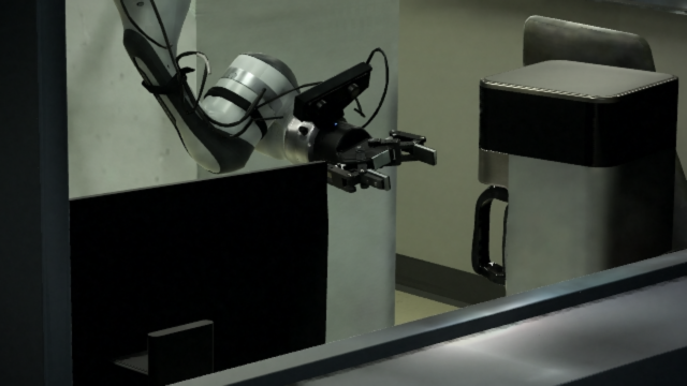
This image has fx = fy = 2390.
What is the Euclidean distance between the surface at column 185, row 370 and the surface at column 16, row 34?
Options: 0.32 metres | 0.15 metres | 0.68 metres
0.68 metres
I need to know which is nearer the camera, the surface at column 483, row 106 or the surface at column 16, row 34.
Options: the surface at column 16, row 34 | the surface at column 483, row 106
the surface at column 16, row 34
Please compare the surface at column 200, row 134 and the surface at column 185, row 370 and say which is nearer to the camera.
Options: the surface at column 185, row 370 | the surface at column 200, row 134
the surface at column 185, row 370
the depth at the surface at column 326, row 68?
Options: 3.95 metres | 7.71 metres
3.95 metres
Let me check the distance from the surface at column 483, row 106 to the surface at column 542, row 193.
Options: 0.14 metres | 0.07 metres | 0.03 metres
0.14 metres
